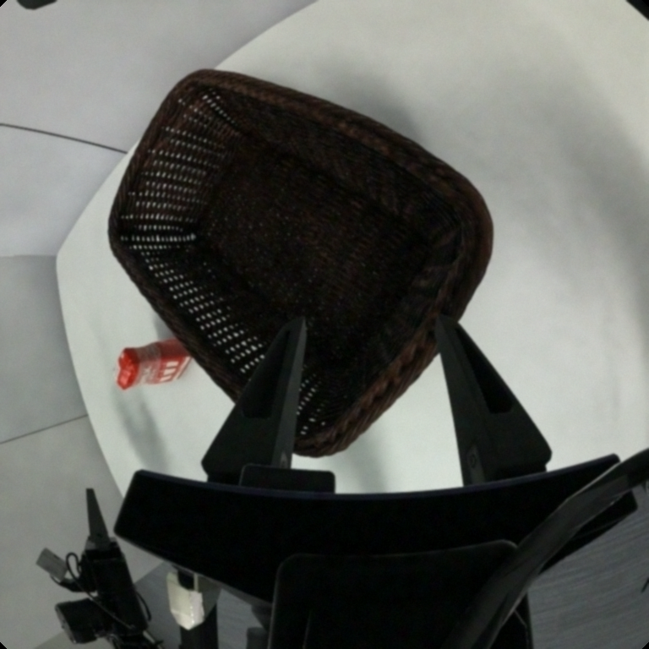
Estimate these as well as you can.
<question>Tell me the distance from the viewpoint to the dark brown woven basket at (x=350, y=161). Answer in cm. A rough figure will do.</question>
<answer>19 cm</answer>
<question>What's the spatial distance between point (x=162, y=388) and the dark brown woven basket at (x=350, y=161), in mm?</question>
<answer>370 mm</answer>
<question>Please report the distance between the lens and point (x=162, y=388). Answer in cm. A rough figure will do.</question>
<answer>39 cm</answer>
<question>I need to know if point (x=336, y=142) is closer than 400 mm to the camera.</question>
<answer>yep</answer>
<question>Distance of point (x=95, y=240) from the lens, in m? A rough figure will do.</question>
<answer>0.44 m</answer>
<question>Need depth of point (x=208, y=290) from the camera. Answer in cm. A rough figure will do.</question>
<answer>26 cm</answer>
